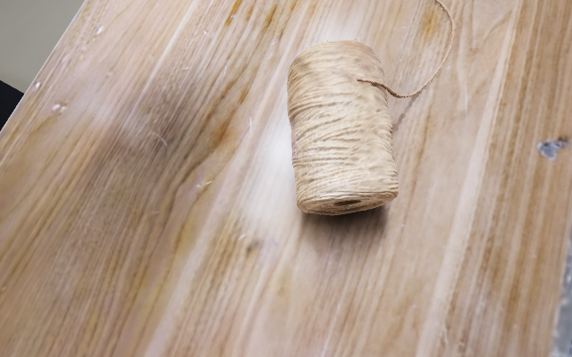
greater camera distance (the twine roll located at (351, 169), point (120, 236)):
Point (120, 236).
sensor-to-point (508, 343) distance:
197 mm.
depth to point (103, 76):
274 mm.
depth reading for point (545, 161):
224 mm.
